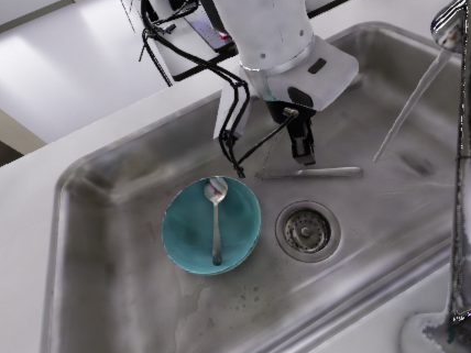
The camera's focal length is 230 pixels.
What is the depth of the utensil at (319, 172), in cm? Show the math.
Actual size ≈ 21.9 cm
Edges: (254, 174), (363, 171)
Apparent size = √((363 − 254)² + (174 − 171)²) = 109 px
Distance from the camera = focal length × actual size / apparent size = 230 × 21.9 / 109 = 46.2 cm
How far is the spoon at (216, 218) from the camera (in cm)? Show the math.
Actual size ≈ 15.6 cm
Edges: (216, 177), (216, 266)
Apparent size = 266 − 177 = 89 px
Distance from the camera = focal length × actual size / apparent size = 230 × 15.6 / 89 = 40.3 cm
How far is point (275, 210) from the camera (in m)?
0.449
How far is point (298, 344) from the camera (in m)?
0.223
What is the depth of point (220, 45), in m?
0.637
